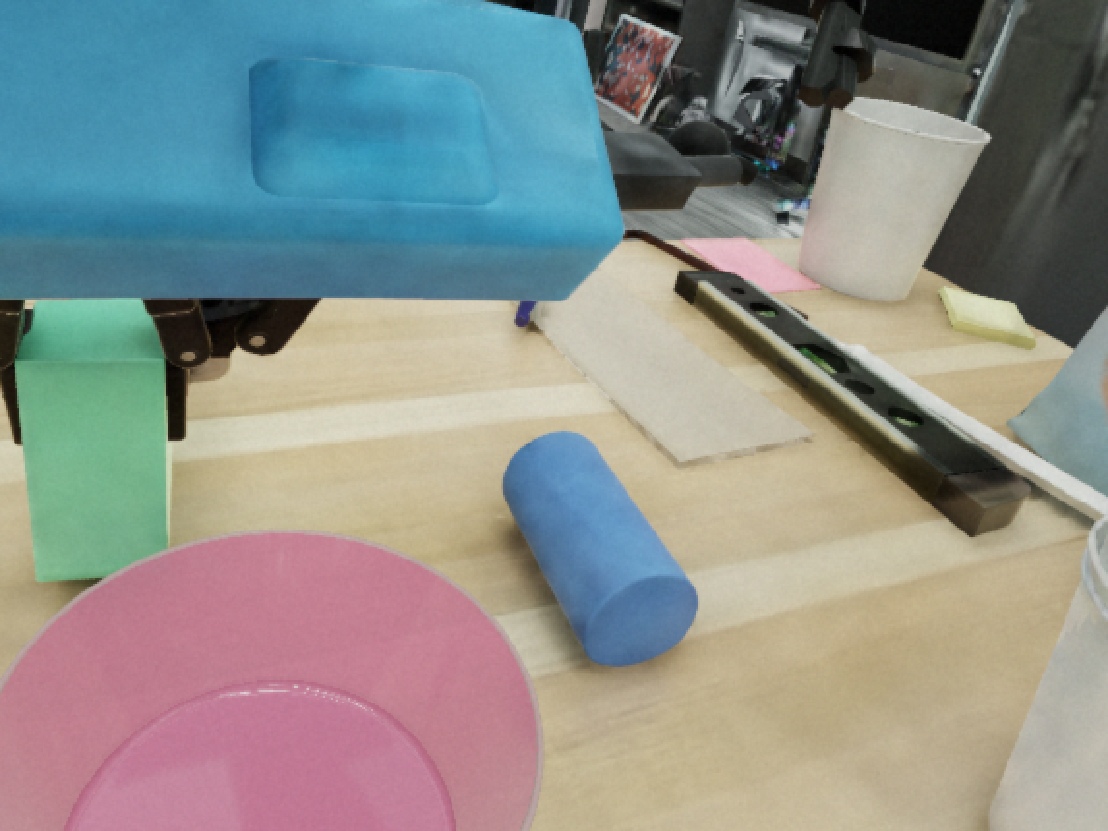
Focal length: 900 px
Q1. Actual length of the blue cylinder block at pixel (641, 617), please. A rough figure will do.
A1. 8 centimetres

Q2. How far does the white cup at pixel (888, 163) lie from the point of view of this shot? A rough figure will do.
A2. 57 centimetres

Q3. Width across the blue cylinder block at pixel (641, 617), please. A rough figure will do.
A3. 4 centimetres

